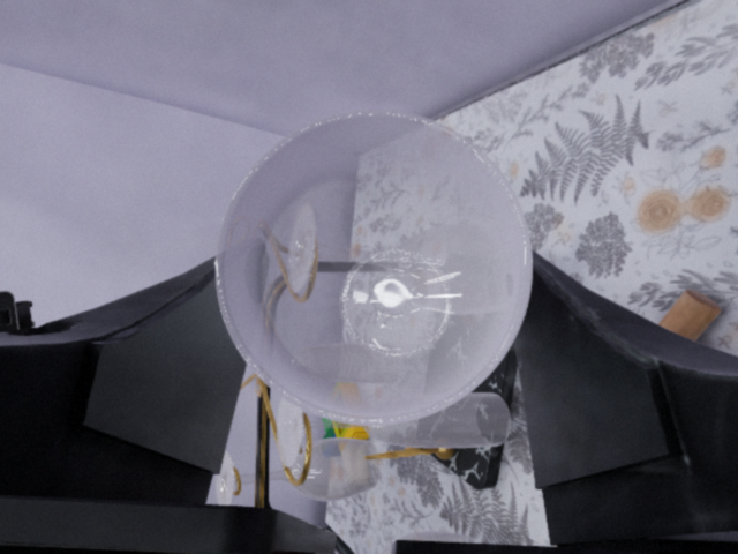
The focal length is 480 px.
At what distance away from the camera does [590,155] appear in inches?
19.20

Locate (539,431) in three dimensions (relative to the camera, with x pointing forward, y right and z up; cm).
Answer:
(12.0, 4.3, -3.9)

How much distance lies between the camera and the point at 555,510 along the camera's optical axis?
0.113m

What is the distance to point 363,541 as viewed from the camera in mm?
791

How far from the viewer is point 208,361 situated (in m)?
0.113

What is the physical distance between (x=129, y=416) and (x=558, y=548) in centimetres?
7.1

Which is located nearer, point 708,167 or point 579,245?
point 708,167

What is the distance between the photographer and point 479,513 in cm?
57.2

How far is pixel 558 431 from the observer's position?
107 mm

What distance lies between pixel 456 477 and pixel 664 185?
417 millimetres

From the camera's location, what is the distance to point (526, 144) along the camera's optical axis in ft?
1.862

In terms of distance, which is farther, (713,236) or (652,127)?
(652,127)

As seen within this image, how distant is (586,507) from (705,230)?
0.379m

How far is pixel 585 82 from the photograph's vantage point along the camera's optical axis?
50.3 centimetres

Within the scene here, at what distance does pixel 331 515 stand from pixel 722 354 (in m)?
0.936

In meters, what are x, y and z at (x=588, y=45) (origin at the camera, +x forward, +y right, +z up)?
(0.520, 0.240, 0.253)

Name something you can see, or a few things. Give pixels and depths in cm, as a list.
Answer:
- wine glass (313, 252): 17.8 cm

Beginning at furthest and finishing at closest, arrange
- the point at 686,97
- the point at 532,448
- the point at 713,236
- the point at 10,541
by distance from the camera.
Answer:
1. the point at 686,97
2. the point at 713,236
3. the point at 532,448
4. the point at 10,541
